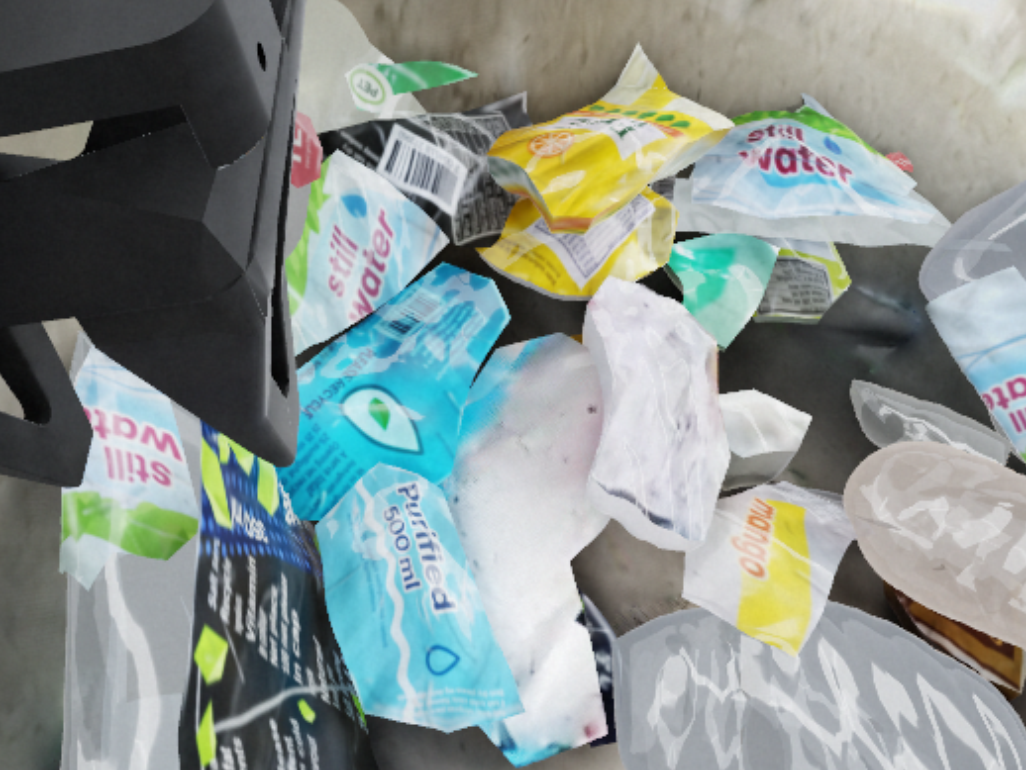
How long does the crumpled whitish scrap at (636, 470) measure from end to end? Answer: 8.7 centimetres
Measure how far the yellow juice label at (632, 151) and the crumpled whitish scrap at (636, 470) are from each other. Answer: 10.4 centimetres
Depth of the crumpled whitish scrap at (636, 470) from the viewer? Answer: 27.4 centimetres
